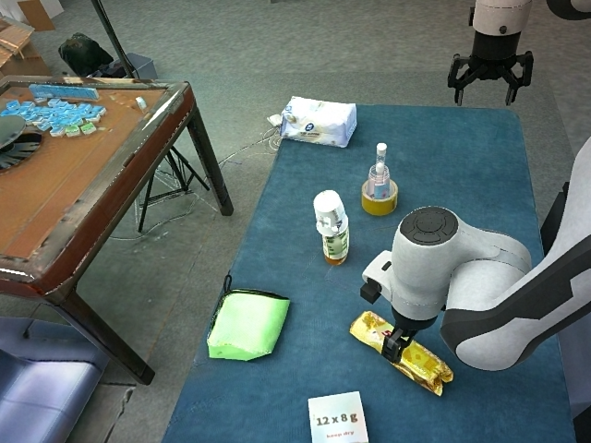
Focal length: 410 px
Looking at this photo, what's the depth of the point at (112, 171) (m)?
about 1.339 meters
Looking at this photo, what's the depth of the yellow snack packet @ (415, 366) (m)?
about 0.764 meters
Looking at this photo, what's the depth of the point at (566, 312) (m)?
about 0.402 meters
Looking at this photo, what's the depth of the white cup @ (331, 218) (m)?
about 0.858 meters
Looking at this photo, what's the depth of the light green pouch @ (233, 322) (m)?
about 0.878 meters
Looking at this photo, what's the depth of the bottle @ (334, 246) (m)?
about 0.935 meters
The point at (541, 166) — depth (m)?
about 2.169 meters
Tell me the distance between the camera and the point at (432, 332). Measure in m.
about 0.852 meters
